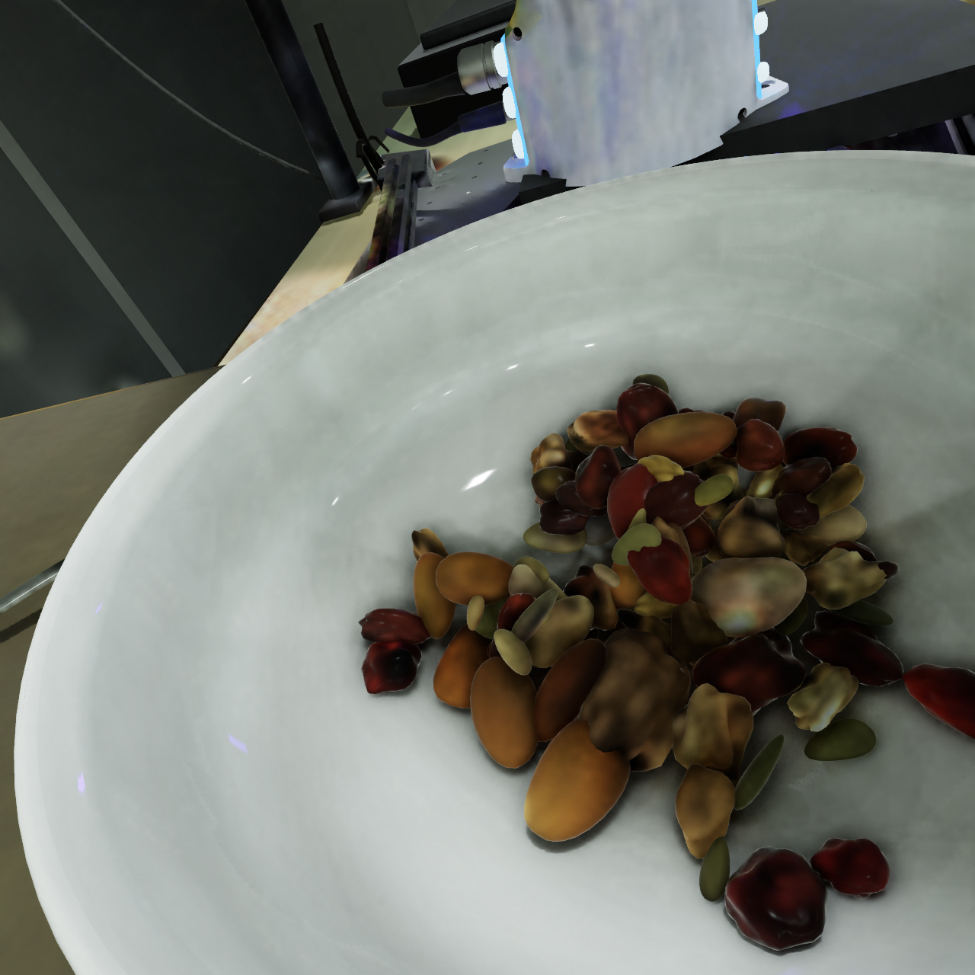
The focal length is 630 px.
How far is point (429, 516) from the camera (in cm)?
15.8
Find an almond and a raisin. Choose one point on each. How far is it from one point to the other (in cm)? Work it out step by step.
Almond: pixel (510, 695), depth ≈ 11.3 cm
Raisin: pixel (824, 455), depth ≈ 12.5 cm
Offset in the image plane ≈ 7.6 cm
Depth offset = 12.5 - 11.3 = 1.2 cm
Straight-line distance = √(offset in the image plane² + depth offset²) = √(7.6² + 1.2²) = 7.7 cm
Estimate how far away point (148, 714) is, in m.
0.094
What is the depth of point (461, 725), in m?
0.120
